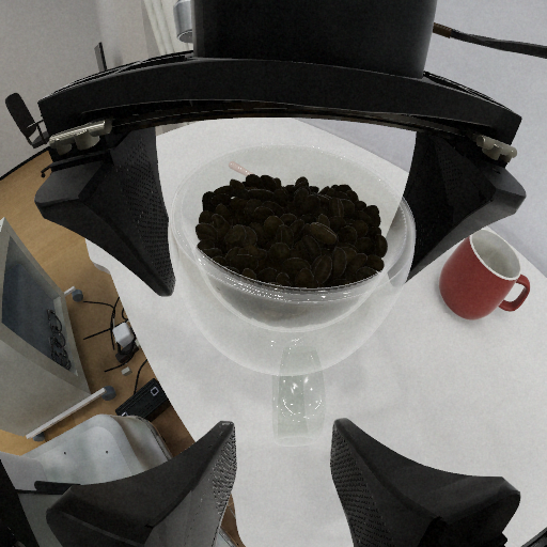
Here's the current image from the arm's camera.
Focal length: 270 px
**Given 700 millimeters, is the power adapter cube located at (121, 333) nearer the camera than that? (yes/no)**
no

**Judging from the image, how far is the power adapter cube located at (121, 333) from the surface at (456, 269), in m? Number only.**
1.130

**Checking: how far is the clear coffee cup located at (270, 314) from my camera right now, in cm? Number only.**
6.7

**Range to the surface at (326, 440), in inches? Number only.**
8.2

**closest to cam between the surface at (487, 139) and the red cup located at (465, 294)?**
surface at (487, 139)

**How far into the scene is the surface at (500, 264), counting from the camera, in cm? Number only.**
26.2

